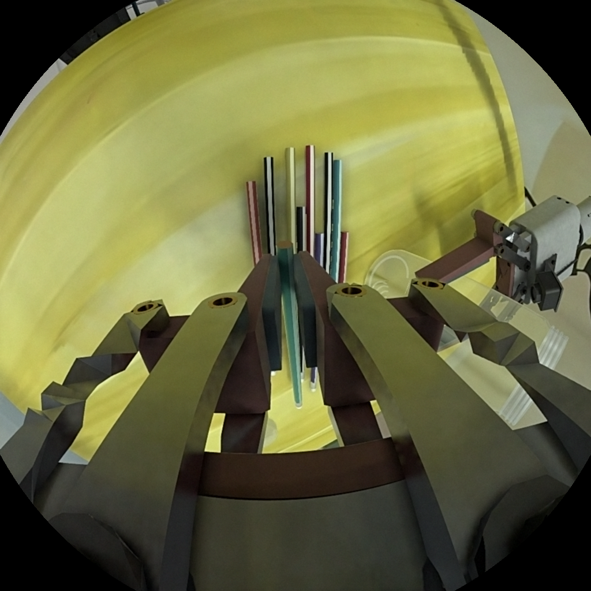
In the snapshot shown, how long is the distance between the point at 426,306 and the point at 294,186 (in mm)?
147

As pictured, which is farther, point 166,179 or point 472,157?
point 472,157

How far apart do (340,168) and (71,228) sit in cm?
22.4

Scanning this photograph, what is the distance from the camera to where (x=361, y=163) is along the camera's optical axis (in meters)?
0.171

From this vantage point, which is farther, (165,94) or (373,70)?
(373,70)

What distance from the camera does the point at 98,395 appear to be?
179mm

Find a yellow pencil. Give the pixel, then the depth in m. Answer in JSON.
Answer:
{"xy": [292, 223], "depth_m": 0.170}

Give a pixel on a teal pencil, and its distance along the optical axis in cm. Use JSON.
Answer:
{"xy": [284, 253], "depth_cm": 9.6}

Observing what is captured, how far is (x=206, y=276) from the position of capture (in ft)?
0.567

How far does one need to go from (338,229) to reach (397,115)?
0.136m

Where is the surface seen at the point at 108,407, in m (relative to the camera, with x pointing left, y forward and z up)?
(0.223, 0.189, -0.133)

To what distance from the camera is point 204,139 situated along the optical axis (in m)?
0.129

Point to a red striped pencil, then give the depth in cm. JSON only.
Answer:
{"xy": [311, 206], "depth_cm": 16.8}

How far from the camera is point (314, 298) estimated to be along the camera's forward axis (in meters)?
0.056

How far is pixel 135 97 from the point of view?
0.095m

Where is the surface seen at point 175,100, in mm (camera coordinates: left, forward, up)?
(87, 108, 141)

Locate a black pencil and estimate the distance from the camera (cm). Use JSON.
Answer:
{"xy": [328, 243], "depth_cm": 18.5}

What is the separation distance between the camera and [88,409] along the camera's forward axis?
18.0 centimetres

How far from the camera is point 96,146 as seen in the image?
0.100 m

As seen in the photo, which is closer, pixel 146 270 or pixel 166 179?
pixel 166 179

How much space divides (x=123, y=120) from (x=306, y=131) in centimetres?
14.2
